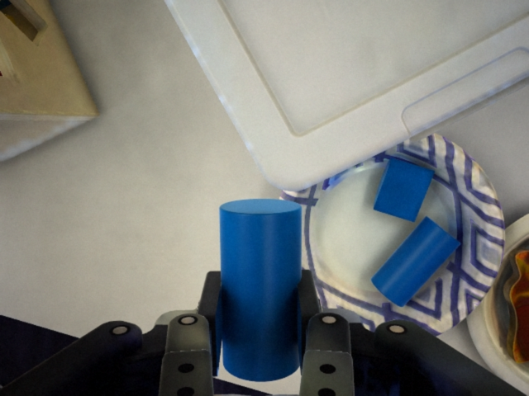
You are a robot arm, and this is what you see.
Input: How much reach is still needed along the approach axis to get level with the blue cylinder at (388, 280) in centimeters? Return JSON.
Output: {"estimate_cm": 13.7}
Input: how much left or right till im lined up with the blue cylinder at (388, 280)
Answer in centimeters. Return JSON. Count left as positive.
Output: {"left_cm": -8.6}
